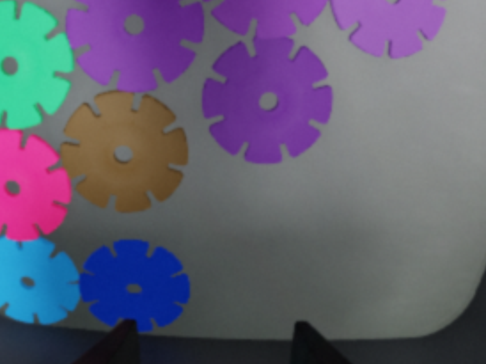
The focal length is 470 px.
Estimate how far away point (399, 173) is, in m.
0.124
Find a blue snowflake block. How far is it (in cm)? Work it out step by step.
Position in the image: (165, 263)
Edge pixels: (80, 274), (189, 295)
Size in pixels = sqrt((189 - 80)**2 + (295 - 274)**2) = 111 px
Physical size ~ 3.2 cm
Depth = focal length * physical size / size in pixels = 470 * 3.2 / 111 = 13.5 cm
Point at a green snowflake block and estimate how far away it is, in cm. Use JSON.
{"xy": [23, 38], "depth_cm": 10.2}
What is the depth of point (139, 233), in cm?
12.7
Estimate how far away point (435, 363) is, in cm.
13.8
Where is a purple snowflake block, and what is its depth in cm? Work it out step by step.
Position in the image: (219, 94)
Edge pixels: (202, 99), (331, 99)
Size in pixels = 331 - 202 = 129 px
Physical size ~ 3.2 cm
Depth = focal length * physical size / size in pixels = 470 * 3.2 / 129 = 11.7 cm
